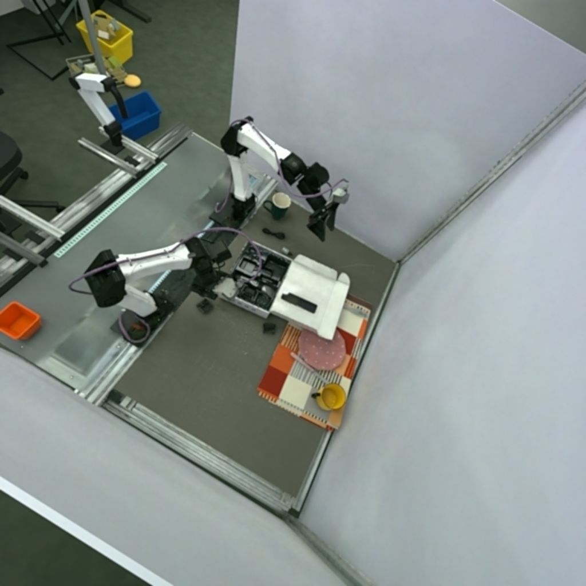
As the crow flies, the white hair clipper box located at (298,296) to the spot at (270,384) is 1.2 ft.
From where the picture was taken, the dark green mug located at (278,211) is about 4.6 ft away.
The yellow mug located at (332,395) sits 3.9 ft from the camera.
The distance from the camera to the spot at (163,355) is 3.7 ft.
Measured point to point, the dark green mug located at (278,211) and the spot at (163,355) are 2.5 ft apart.
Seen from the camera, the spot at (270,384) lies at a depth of 3.8 ft.
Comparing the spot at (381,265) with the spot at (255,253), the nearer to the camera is the spot at (255,253).
